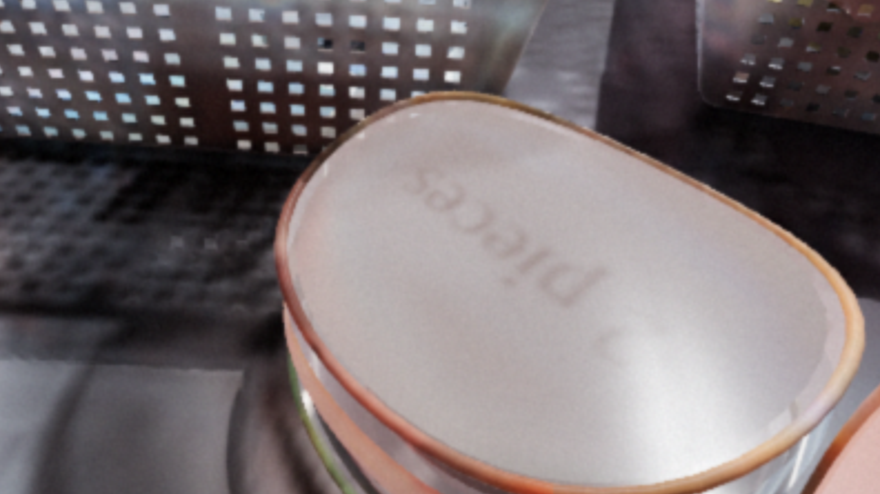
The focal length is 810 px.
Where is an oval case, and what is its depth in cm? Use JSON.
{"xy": [492, 370], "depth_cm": 19.9}
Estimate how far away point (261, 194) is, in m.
0.345
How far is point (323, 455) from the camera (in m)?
0.242
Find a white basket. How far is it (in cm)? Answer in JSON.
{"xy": [130, 25], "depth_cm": 30.7}
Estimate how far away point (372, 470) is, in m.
0.209
